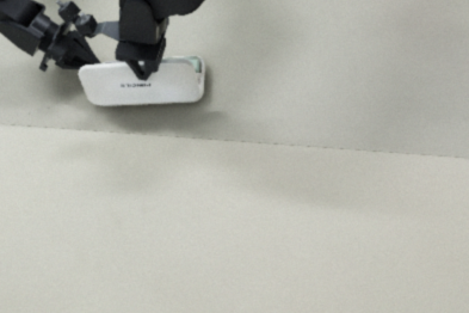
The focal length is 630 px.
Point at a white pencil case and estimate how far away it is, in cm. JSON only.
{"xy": [102, 77], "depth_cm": 106.6}
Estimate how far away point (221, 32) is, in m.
1.16
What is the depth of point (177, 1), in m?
0.87
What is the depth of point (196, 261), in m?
0.96
